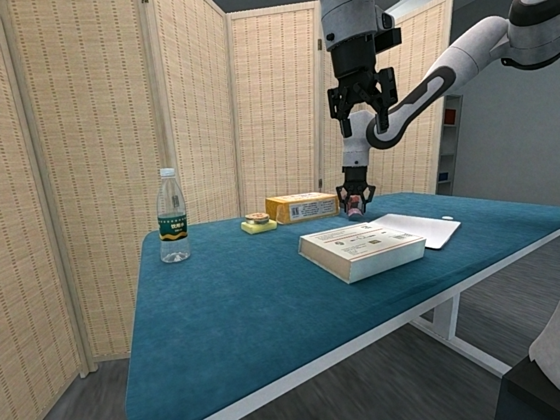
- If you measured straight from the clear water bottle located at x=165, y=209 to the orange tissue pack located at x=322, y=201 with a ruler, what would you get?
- Somewhere around 54.7 centimeters.
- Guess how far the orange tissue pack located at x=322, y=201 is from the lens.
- I'd say 86.6 centimeters.
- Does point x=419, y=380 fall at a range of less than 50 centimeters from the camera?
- No
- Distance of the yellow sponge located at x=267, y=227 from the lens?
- Its depth is about 73.2 centimeters.
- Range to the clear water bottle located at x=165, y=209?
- The depth is 49.5 centimeters.
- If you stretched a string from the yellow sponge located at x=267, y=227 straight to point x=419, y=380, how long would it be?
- Estimated: 95.2 centimeters.
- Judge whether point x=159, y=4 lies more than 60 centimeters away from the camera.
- Yes
